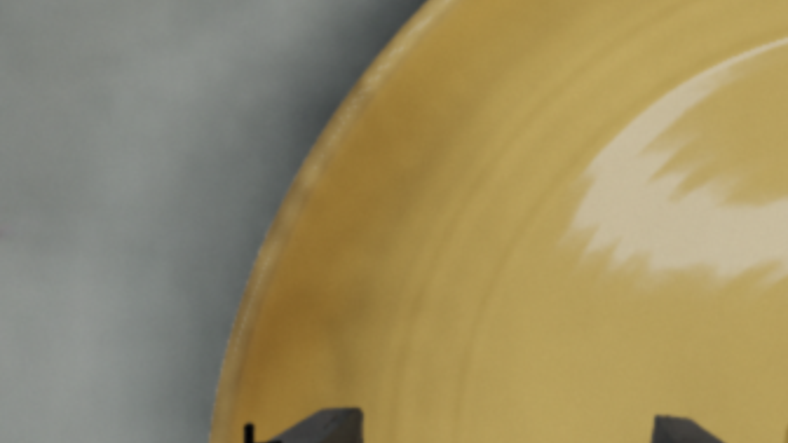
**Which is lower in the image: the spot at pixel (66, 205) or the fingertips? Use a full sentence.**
The fingertips are lower in the image.

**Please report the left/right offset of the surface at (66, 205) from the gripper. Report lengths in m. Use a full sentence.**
Lining my fingers up with the surface at (66, 205) takes a sideways move of 0.066 meters to the left.

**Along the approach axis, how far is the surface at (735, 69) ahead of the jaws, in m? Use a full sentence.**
Only counting the approach direction, the surface at (735, 69) is forward of the fingertip plane by 0.072 meters.

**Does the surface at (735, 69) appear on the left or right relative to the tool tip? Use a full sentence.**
The surface at (735, 69) lies to the gripper's right.

